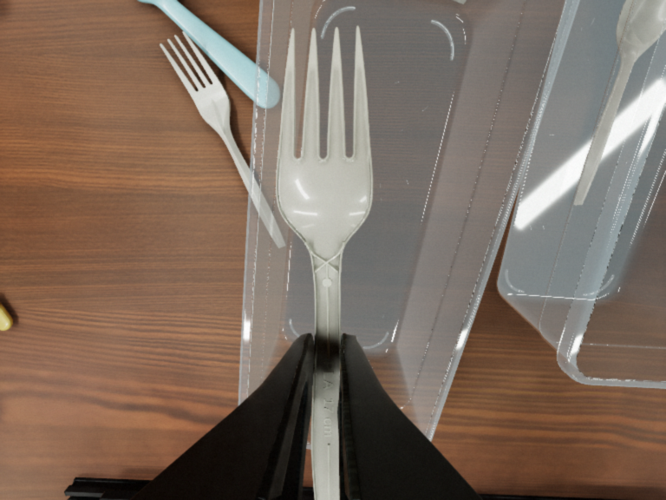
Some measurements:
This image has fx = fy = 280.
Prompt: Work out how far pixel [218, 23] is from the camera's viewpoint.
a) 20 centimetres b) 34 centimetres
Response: a) 20 centimetres

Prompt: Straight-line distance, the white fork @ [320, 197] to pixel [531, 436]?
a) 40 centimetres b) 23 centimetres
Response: a) 40 centimetres

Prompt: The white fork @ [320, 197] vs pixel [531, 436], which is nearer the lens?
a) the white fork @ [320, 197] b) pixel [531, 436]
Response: a) the white fork @ [320, 197]

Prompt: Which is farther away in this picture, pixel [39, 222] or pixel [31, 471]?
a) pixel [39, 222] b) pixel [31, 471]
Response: b) pixel [31, 471]

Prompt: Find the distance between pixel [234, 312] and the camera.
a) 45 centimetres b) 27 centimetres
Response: b) 27 centimetres

